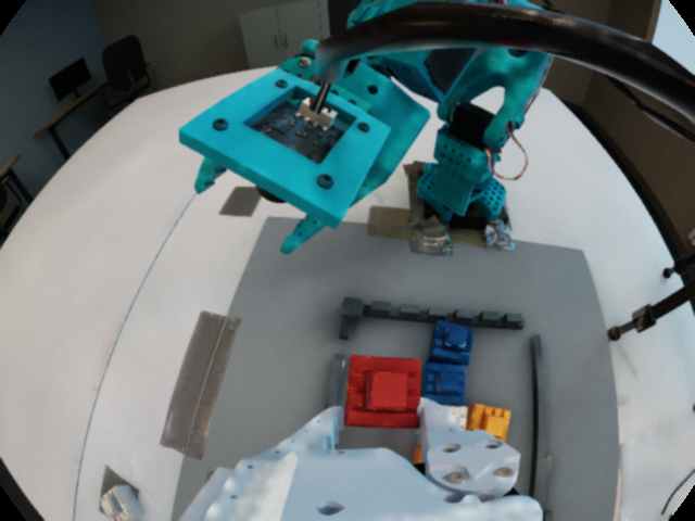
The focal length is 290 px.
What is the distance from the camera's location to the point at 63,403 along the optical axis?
18.8 centimetres

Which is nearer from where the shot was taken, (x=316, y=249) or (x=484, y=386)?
(x=484, y=386)

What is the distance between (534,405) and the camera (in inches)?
7.21

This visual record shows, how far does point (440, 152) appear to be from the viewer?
227 millimetres

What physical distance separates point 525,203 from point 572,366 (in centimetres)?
22.3

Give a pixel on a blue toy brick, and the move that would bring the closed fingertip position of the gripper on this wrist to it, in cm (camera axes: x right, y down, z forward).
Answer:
(452, 335), offset (6.7, -1.5, 7.7)

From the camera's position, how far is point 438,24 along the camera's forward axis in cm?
1.4

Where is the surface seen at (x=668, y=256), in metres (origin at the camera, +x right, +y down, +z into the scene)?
(0.541, -0.006, 0.258)

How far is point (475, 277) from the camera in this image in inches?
10.44

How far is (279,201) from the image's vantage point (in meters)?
0.081

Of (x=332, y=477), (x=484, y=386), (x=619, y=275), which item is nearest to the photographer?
(x=332, y=477)

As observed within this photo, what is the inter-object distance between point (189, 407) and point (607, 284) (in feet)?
1.556

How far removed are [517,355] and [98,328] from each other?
18.14 inches

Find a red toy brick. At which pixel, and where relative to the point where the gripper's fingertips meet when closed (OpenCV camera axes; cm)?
(382, 395), offset (0.2, -2.0, -2.2)

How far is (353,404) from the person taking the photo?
0.353 feet

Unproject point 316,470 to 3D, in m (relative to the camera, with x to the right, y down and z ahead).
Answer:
(-0.006, 0.042, 0.046)

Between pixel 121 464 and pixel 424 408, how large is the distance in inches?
11.46

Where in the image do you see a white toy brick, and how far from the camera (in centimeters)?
(122, 491), 13.6 centimeters

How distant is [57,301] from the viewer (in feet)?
0.899

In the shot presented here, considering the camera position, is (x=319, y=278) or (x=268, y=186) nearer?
(x=268, y=186)
